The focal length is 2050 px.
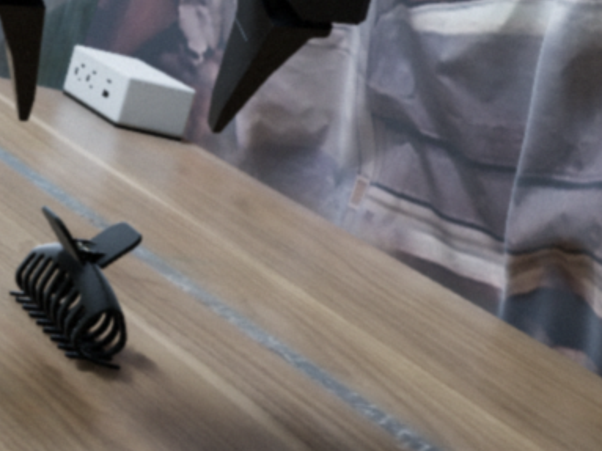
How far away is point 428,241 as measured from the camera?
1.468 metres

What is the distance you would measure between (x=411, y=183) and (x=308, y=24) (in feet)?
1.972

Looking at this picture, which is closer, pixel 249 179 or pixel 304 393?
pixel 304 393

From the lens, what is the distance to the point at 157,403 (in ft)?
2.914

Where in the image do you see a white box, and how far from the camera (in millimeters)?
[87, 84], 1775 millimeters

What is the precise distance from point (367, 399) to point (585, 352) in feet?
1.018

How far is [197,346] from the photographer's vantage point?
101.5 centimetres

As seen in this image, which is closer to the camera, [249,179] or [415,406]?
[415,406]

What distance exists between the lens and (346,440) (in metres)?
0.920

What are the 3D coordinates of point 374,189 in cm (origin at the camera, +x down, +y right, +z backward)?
(-2.7, 5.5, -152.8)

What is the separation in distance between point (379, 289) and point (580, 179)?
5.75 inches

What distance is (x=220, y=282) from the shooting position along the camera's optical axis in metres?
1.192

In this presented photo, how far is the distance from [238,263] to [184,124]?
18.99 inches

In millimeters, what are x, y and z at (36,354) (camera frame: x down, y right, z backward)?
(57, -117, -909)

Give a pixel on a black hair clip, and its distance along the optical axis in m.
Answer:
(87, 282), 0.927 m

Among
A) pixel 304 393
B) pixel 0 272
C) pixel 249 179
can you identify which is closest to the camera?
pixel 304 393

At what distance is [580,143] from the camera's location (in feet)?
4.255

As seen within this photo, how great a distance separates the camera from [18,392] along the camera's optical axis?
84.1 centimetres

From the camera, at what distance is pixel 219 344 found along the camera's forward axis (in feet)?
3.386
